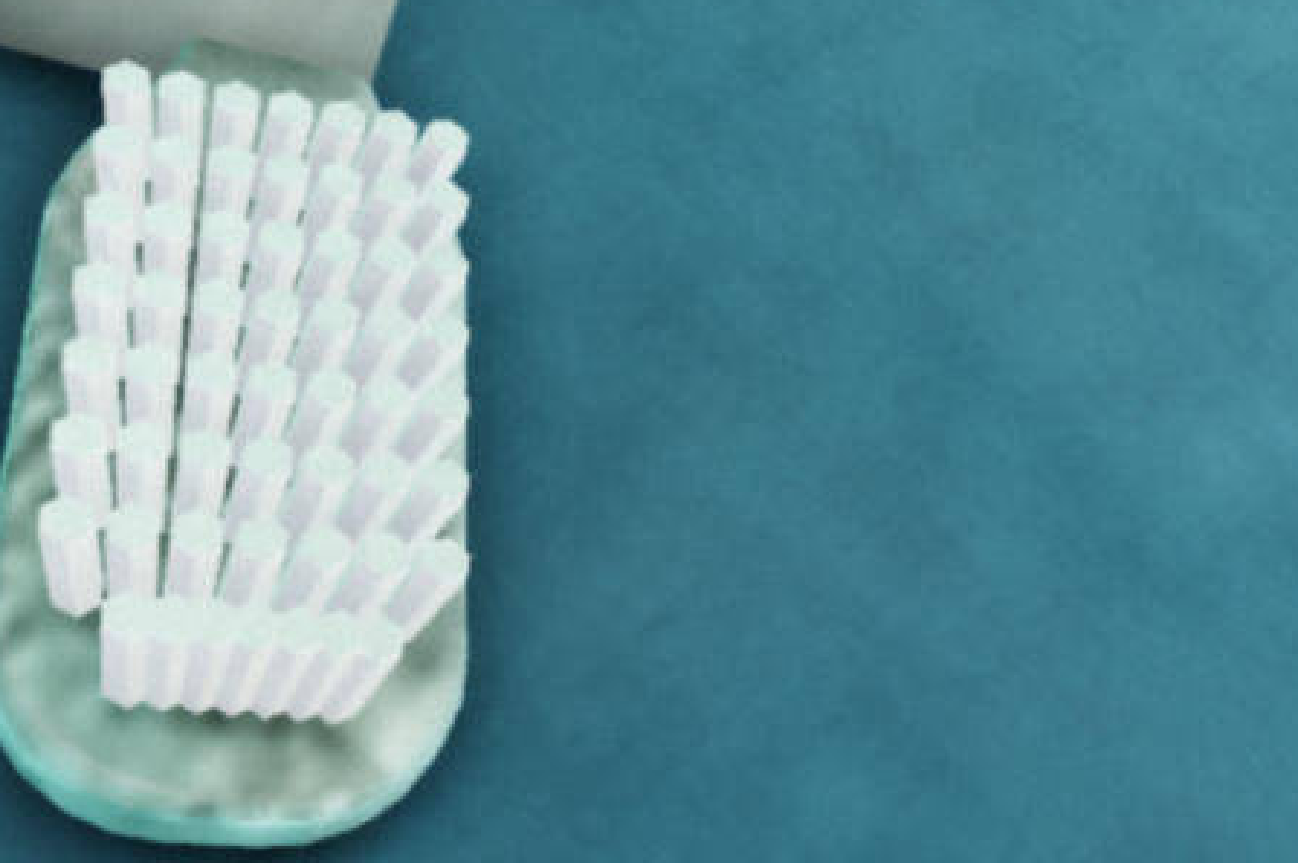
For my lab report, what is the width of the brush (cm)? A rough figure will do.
3 cm

